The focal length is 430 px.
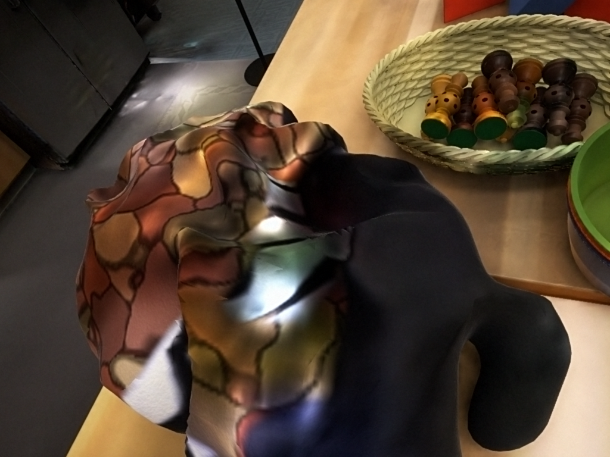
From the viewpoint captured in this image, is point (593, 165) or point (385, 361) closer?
point (385, 361)

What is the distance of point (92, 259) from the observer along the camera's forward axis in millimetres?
263

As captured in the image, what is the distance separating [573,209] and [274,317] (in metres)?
0.20

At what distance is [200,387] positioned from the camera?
18.1 centimetres

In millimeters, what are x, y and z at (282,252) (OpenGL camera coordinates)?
(-11, -12, -212)

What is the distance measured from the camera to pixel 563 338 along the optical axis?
0.23 metres

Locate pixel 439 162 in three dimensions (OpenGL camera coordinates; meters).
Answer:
(0.118, 0.058, -0.372)

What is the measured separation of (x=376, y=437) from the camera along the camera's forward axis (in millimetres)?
196

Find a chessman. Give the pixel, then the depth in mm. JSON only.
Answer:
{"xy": [560, 77], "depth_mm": 366}

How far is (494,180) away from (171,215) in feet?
0.92

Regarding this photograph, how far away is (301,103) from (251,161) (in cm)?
27.7

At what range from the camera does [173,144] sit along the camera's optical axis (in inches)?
11.30

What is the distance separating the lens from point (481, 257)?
33.9cm

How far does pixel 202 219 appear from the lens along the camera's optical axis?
9.42 inches

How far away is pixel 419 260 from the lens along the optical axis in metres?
0.23

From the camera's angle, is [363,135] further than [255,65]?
No

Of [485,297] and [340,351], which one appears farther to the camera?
[485,297]

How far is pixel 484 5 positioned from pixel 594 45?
0.17 m
